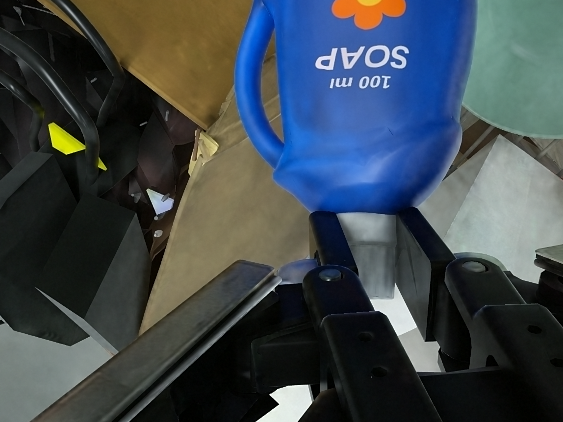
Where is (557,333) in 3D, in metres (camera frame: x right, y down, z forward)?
(0.045, 0.020, 0.096)

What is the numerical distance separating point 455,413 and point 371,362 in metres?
0.014

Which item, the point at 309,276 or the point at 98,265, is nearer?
the point at 309,276

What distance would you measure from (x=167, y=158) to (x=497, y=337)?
28.5 cm

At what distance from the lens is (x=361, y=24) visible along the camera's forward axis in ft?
0.522

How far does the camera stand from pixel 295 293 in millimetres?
130

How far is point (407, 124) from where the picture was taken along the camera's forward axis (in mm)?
154

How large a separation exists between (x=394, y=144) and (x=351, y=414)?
0.290 feet

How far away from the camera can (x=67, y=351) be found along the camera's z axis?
3.787ft

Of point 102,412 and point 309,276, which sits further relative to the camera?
point 309,276

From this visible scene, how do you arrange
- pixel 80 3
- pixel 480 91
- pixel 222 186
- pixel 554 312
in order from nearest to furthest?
pixel 554 312 → pixel 80 3 → pixel 222 186 → pixel 480 91

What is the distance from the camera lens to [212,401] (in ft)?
0.349

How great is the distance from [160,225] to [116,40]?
0.180 meters

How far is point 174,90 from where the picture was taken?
0.869 feet

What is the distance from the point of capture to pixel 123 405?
8.3 cm

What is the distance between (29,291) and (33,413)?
2.704 ft

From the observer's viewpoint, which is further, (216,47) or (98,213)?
(98,213)

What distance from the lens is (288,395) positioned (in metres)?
0.454

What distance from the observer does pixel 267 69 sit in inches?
10.69

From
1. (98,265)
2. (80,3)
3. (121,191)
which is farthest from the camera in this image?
(121,191)

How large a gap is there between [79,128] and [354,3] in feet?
0.786

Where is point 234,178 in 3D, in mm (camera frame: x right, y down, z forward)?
(-26, -19, 328)

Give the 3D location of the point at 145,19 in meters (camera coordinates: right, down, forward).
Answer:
(-0.066, -0.093, 0.281)
